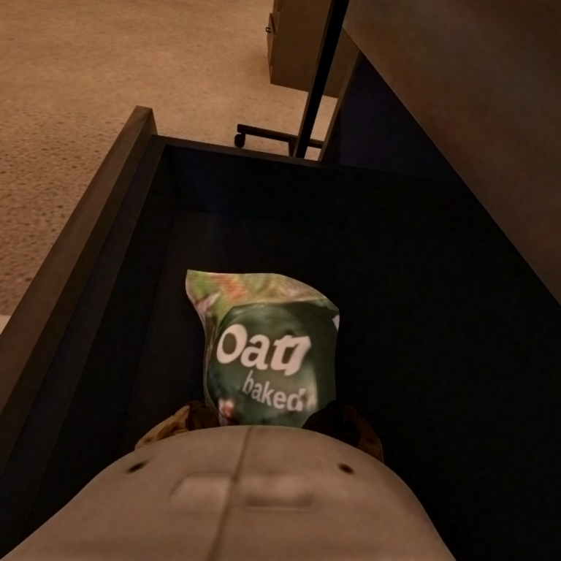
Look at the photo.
[request] please estimate depth for the spot at pixel <116, 443>
I need it in millimetres.
[reply] 196
[request] How far does the laptop table at <336, 11> lie from the point of view of this shot? I need it in millimetres.
[reply] 639
[request] Which is nearest the camera out of the spot at pixel <269, 212> and the spot at pixel <298, 342>?
[reply] spot at pixel <298, 342>
[request] closest to cam between the spot at pixel <370, 191> and the spot at pixel <186, 516>?
[reply] spot at pixel <186, 516>
[request] The spot at pixel <440, 215> is how far from the camera? I need it in millimetres.
[reply] 401
[request] What is the direct line distance between the spot at pixel <298, 342> and the spot at pixel <186, 516>? I need it in millimetres.
[reply] 119
[request] Determine whether the spot at pixel <137, 222> is located at a distance greater than 120 millimeters from the camera.
[reply] Yep
